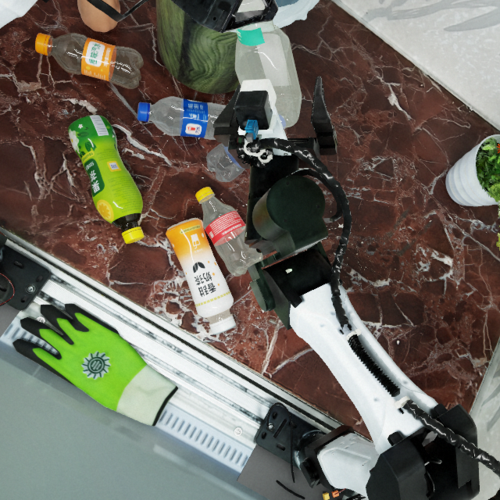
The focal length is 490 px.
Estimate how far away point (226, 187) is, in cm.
86.5
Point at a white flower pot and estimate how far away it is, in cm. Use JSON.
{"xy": [490, 175], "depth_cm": 89.1}
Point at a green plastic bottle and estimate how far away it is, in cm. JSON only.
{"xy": [104, 176], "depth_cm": 74.1}
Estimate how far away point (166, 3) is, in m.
0.68
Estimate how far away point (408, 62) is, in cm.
102.3
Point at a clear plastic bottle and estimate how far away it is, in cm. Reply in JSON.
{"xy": [86, 56], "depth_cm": 76.7}
